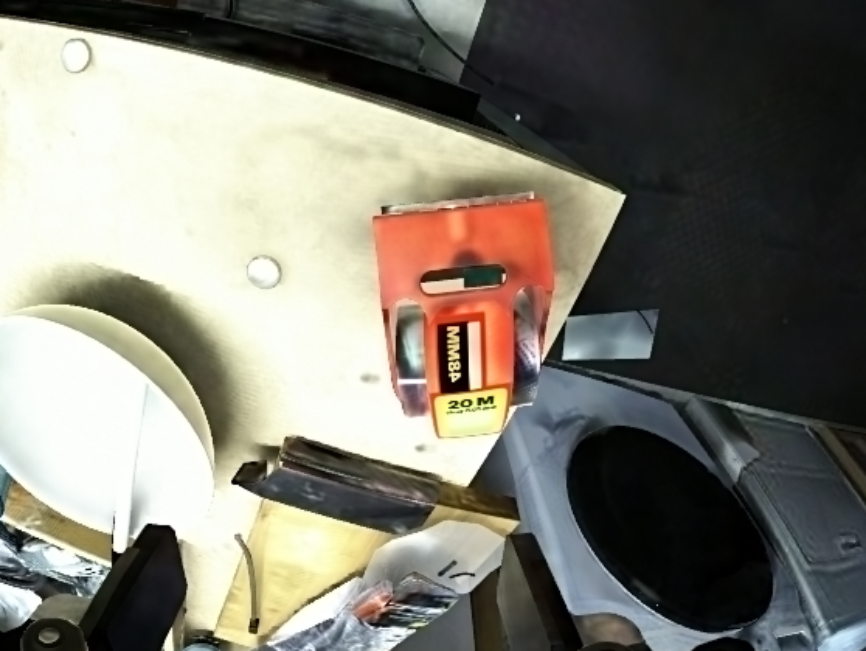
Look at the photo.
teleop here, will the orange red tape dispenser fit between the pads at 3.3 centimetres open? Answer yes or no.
No
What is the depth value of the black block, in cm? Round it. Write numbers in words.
Twenty-five centimetres
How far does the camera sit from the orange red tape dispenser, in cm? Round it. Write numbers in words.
Sixteen centimetres
